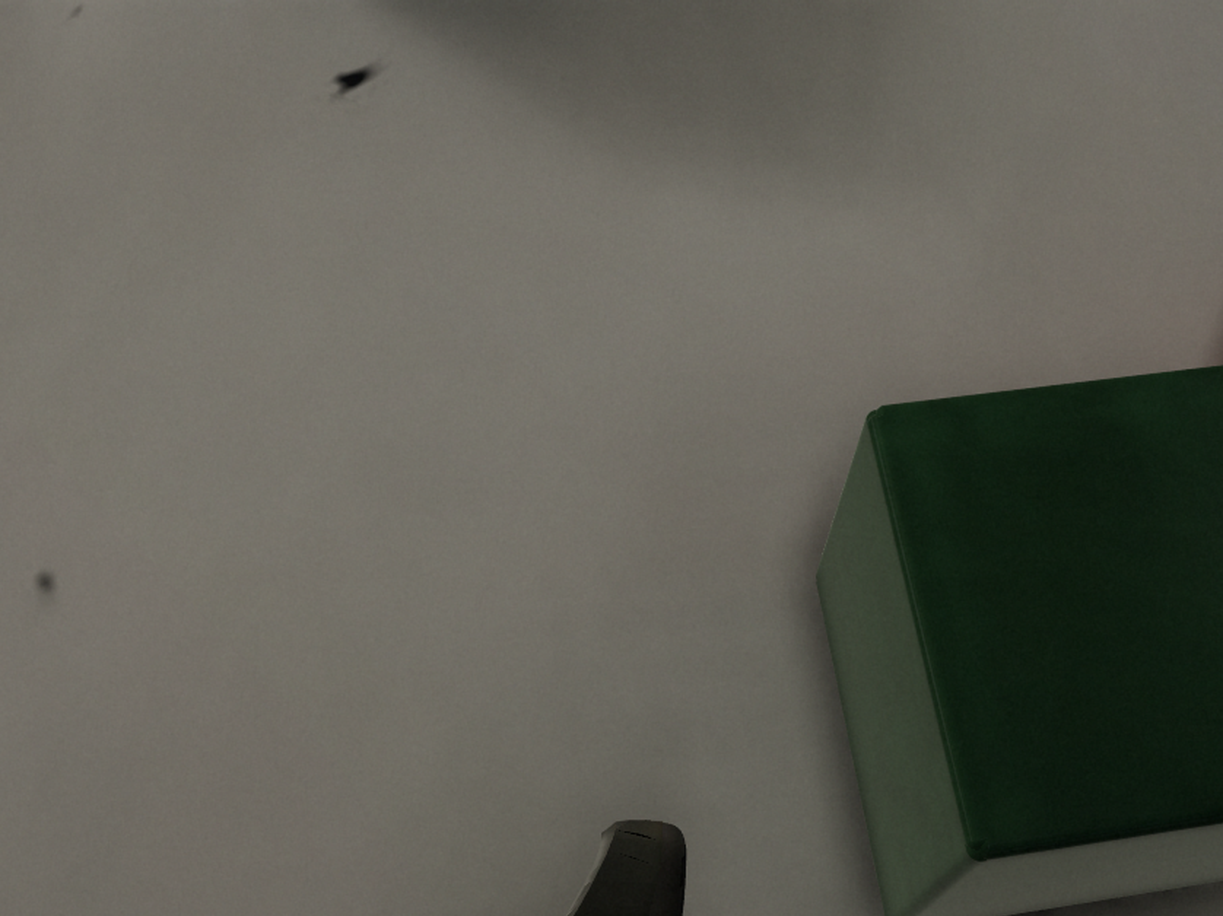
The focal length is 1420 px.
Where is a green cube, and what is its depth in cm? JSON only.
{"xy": [1042, 581], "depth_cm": 14.6}
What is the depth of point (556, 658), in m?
0.192
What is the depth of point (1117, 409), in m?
0.155
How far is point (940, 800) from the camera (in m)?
0.143
